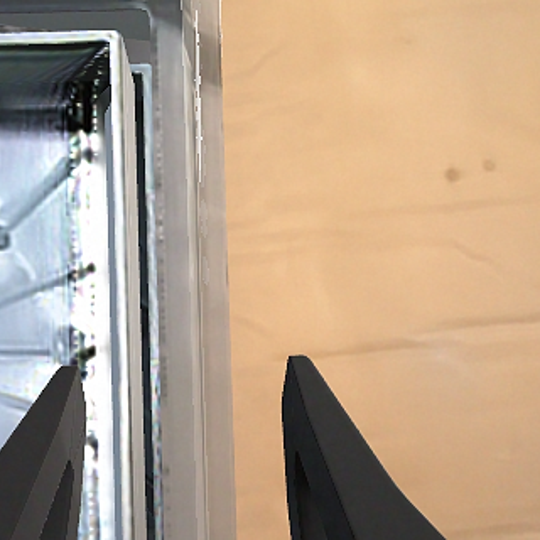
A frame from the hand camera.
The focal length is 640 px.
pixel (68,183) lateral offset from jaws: Left by 0.029 meters
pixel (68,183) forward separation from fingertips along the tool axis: 0.061 meters
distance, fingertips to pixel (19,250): 0.065 meters
